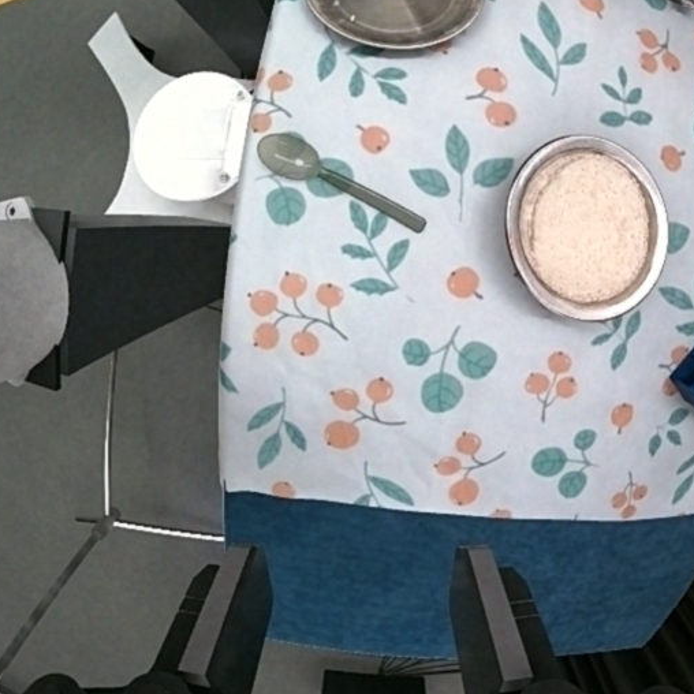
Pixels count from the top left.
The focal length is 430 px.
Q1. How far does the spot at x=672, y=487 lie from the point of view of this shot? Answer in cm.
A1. ~34.5 centimetres

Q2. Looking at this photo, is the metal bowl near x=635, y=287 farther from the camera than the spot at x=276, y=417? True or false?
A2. false

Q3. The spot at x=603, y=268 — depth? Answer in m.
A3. ~0.278 metres

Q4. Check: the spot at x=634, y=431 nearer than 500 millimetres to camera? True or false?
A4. true

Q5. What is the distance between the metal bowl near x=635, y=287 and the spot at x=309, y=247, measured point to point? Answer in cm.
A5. ~24.7 centimetres

